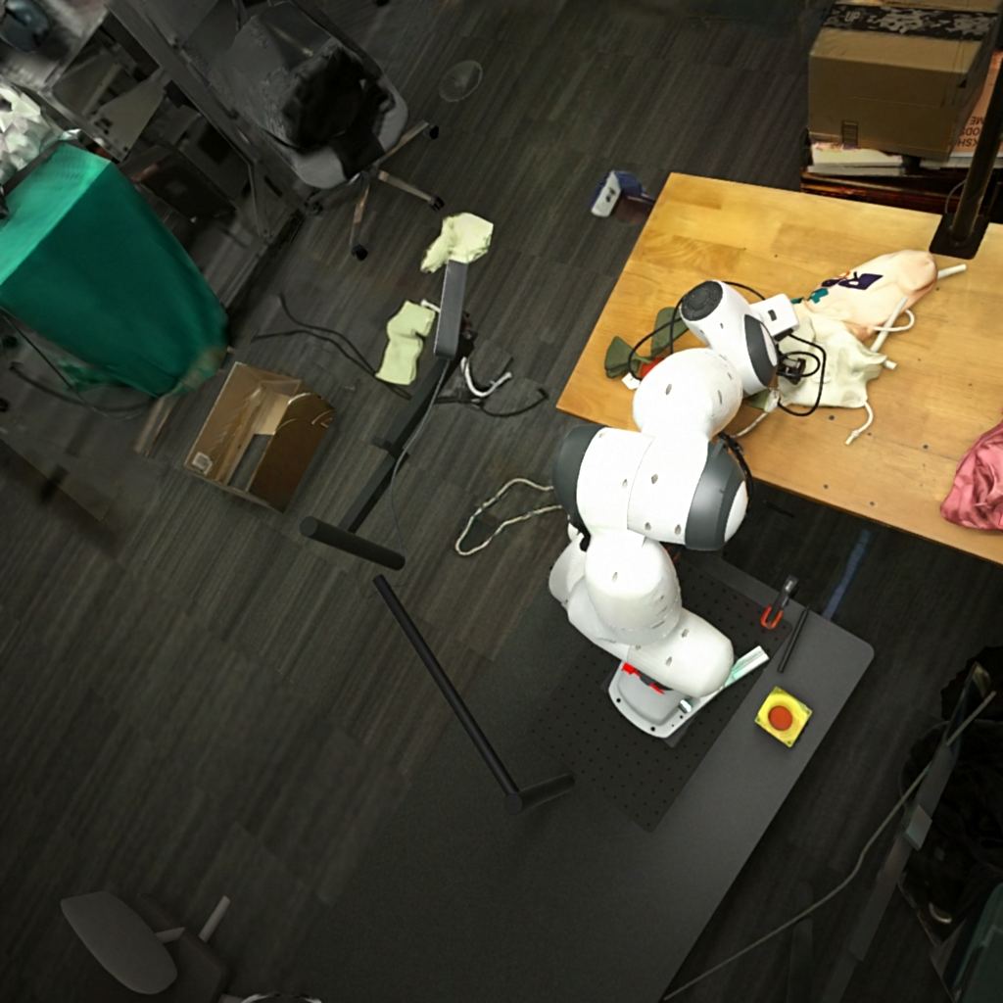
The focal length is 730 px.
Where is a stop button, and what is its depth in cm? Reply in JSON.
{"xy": [788, 724], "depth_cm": 122.6}
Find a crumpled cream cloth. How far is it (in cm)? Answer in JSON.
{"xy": [830, 311], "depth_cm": 134.4}
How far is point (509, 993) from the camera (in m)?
1.36
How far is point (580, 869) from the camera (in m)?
1.38
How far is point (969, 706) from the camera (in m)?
0.90
